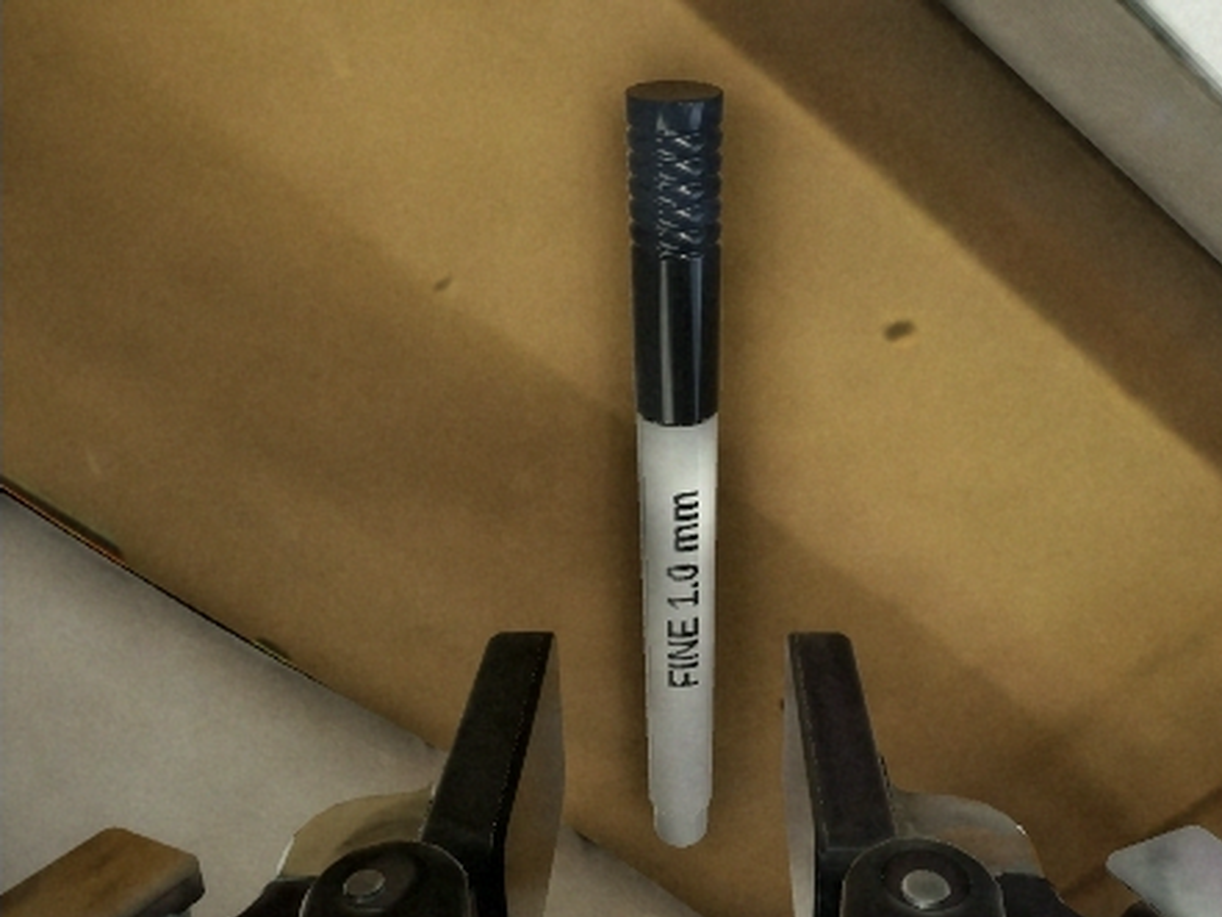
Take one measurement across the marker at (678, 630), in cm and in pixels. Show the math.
True span ≈ 1.1 cm
Opposite edges: (646, 630), (714, 630)
Span in pixels = 714 - 646 = 68 px
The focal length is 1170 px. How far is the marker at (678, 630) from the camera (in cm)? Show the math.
Depth = focal length × true span / span in pixels = 1170 × 1.1 / 68 = 18.9 cm
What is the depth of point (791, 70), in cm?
15.2
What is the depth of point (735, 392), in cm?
17.8
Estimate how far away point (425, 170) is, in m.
0.164
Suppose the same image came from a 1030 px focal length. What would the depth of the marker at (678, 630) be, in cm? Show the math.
Depth = focal length × true span / span in pixels = 1030 × 1.1 / 68 = 16.7 cm
